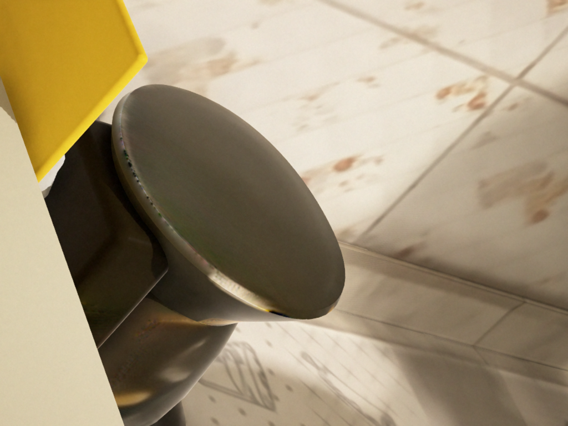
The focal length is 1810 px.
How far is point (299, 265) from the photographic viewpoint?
100.7cm

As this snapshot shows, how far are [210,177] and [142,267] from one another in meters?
0.07

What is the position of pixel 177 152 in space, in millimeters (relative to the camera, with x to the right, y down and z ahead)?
(-59, -33, 998)

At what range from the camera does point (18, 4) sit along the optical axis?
89.8 centimetres

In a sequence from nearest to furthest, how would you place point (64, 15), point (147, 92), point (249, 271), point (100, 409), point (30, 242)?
point (100, 409)
point (30, 242)
point (64, 15)
point (249, 271)
point (147, 92)

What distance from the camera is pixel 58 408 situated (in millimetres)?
724

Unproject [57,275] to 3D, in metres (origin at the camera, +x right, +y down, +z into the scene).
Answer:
(-0.098, 0.027, 0.787)

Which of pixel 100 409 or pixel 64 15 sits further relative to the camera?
pixel 64 15

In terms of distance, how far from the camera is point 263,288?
3.170 ft

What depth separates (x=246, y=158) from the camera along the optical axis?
3.453ft

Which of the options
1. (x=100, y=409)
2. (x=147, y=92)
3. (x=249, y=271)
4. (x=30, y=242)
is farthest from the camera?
(x=147, y=92)

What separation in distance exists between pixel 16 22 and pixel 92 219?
0.391ft

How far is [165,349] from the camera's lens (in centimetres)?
101.9

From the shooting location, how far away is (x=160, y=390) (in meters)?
1.04

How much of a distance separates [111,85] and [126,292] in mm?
174

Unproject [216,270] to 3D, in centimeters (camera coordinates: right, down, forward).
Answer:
(-3.6, 3.0, 94.8)

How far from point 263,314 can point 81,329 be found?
0.702ft

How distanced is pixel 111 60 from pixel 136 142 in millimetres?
150

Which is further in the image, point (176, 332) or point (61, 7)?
point (176, 332)

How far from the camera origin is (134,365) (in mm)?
1021

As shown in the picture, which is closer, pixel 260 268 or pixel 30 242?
pixel 30 242

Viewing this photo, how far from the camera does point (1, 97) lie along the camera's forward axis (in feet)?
2.82

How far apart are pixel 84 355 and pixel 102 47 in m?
0.16
